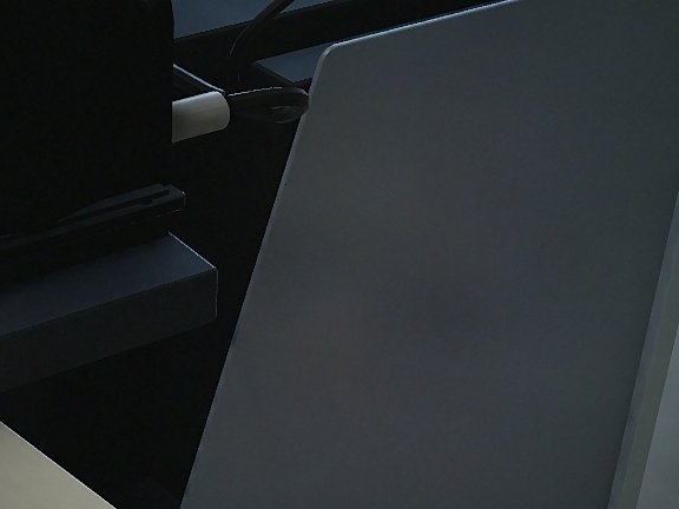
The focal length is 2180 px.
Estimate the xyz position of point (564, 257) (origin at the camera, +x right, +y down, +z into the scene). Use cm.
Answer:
(10.8, 0.1, 105.6)

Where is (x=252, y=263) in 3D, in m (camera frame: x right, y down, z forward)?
(-0.039, 0.004, 0.973)

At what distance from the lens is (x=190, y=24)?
0.923m

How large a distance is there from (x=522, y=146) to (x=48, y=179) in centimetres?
38.6

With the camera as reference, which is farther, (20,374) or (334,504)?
(334,504)

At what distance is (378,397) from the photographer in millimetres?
1010

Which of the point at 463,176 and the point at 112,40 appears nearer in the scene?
the point at 112,40

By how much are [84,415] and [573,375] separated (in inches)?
9.69

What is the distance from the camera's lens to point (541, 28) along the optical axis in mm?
980

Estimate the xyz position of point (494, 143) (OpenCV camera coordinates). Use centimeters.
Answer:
(7.0, -5.0, 99.0)

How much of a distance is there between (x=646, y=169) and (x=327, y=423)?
210mm

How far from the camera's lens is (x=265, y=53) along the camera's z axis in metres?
0.939

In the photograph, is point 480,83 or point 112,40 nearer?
point 112,40

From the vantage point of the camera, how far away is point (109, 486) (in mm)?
1077

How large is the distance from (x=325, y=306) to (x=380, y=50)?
0.119 meters

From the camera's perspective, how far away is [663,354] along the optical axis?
112.8 centimetres

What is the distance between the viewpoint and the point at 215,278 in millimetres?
684

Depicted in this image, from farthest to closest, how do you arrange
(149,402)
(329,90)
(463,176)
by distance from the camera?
(149,402) → (463,176) → (329,90)

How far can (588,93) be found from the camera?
1.019m

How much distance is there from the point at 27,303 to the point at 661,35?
467 millimetres

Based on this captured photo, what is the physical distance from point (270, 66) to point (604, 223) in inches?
8.51

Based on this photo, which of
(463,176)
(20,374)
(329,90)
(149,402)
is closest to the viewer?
(20,374)

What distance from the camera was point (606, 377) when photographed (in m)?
1.117
